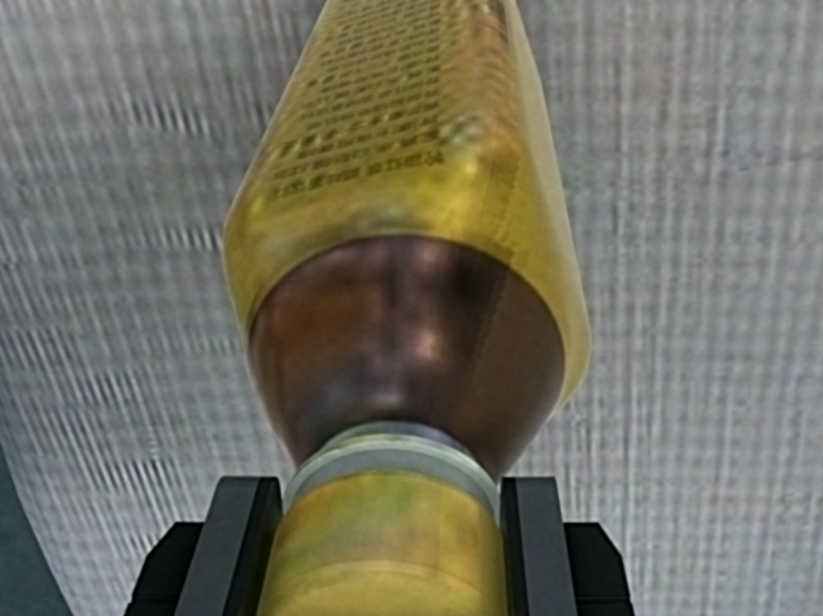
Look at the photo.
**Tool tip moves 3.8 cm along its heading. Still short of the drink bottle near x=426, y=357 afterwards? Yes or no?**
no

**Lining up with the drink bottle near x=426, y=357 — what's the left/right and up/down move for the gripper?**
Aligning the claw with the drink bottle near x=426, y=357 in the gripper's own frame takes 0.5 cm right and 1.6 cm up.

